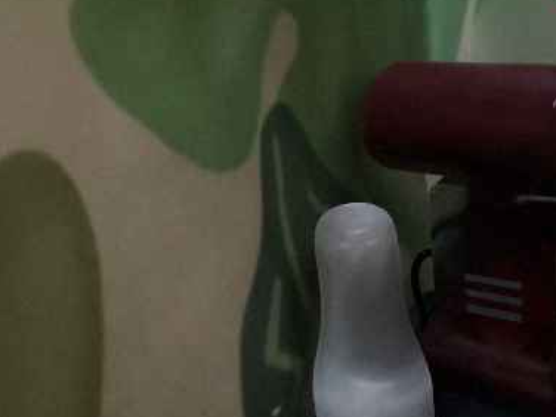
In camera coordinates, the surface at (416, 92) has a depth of 43.7 cm.
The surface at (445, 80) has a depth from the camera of 43.1 cm.
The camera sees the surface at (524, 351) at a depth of 44.9 cm.
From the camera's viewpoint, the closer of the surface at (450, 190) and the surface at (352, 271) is the surface at (352, 271).
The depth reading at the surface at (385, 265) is 35.7 cm.
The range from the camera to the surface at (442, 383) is 48.3 cm.
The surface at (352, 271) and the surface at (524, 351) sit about 15.6 cm from each other.
